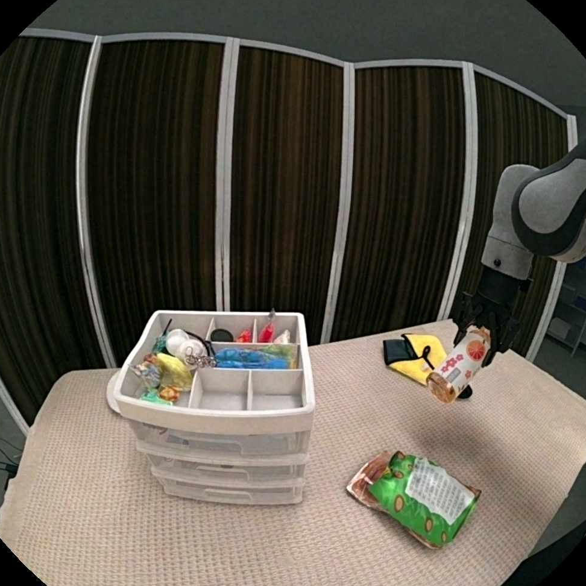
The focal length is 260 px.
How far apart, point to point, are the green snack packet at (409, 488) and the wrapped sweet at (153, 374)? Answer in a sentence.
Between the green snack packet at (409, 488) and the wrapped sweet at (153, 374), the distance is 370 millimeters.
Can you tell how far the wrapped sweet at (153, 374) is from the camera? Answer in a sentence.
From the look of it, the wrapped sweet at (153, 374) is 256 millimeters from the camera.
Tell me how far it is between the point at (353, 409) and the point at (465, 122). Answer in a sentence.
The segment joining the point at (353, 409) and the point at (465, 122) has a length of 987 millimeters.
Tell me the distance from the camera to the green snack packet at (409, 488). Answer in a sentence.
Along the camera's viewing axis, the green snack packet at (409, 488) is 267 millimeters out.
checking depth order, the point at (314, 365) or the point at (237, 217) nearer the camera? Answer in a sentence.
Measured from the camera, the closer of the point at (314, 365) and the point at (237, 217) is the point at (314, 365).
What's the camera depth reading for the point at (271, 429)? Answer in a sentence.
The distance between the lens and the point at (271, 429) is 225 millimeters.
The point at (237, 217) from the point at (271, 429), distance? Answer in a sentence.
The estimated distance from the point at (271, 429) to the point at (237, 217) is 781 millimeters.
